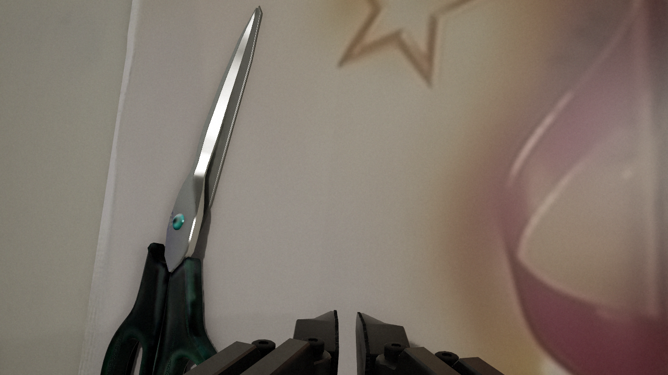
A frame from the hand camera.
The distance between the camera and the green handled scissors seen at (174, 295) comes out to 294 millimeters.
The distance between the camera and point (239, 197) comes out to 303 millimeters.
The distance between the camera and point (297, 1) comes out to 310 millimeters.
The distance between the camera and point (350, 256) comes out to 268 millimeters.
